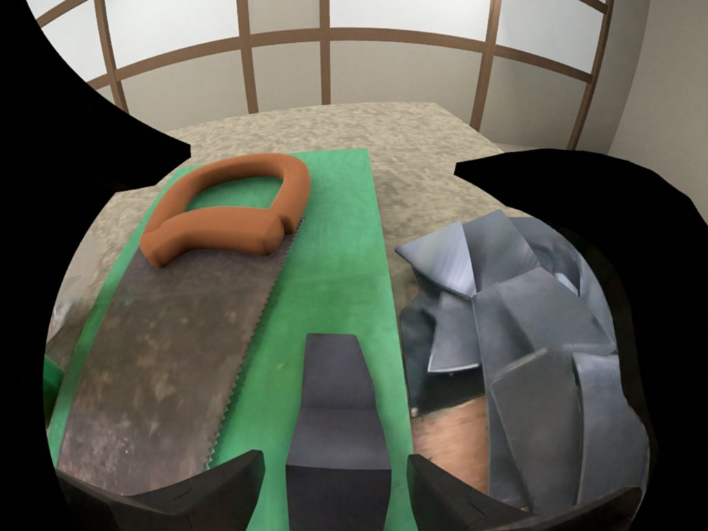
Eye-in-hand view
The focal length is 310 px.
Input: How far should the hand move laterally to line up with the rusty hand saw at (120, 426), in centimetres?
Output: Left: 12.1cm.
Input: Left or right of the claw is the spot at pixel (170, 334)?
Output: Left.
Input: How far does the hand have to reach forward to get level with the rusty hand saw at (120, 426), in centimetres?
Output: 2.2cm.
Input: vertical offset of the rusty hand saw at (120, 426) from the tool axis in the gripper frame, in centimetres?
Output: Down: 1.3cm.
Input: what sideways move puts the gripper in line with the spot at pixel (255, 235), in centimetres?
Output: Left: 6.0cm.
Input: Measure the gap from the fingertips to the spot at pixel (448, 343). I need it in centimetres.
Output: 10.5cm.
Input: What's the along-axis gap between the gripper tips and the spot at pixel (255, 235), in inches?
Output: 4.0in.
